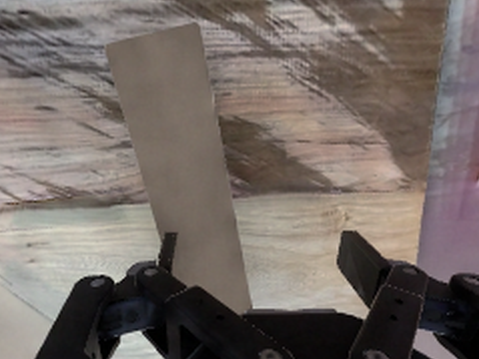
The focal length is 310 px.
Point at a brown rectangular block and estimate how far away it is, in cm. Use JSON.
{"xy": [167, 79], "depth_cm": 15.8}
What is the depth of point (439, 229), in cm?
28.5
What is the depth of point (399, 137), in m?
0.236
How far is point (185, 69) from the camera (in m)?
0.156
